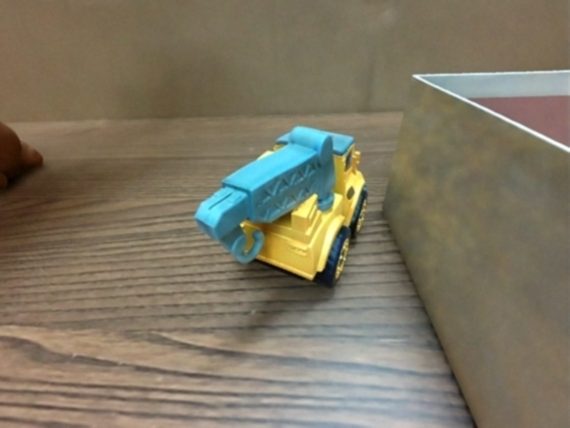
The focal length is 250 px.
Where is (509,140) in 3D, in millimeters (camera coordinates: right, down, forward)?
(65, -21, 73)

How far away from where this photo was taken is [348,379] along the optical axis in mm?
104

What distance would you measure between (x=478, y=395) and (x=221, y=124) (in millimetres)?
399

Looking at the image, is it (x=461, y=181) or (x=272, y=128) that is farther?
(x=272, y=128)

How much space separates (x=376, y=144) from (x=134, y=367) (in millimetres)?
298

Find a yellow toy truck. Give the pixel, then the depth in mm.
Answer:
(306, 215), 99 mm

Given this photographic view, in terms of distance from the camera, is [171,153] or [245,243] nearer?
[245,243]

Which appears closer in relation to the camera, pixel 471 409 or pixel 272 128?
pixel 471 409

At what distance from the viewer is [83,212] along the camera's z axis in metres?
0.21

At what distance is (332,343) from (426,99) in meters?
0.12

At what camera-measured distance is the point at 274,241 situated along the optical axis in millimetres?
113

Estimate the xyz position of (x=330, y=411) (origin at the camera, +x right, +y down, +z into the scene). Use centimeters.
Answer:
(1.7, 7.5, 9.5)

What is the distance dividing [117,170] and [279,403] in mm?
278

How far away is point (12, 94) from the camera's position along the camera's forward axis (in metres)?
0.42

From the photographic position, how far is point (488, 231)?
8.1 centimetres

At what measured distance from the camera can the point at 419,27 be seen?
13.29 inches

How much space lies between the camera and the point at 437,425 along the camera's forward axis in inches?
3.58

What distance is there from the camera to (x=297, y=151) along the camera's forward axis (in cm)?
9.9
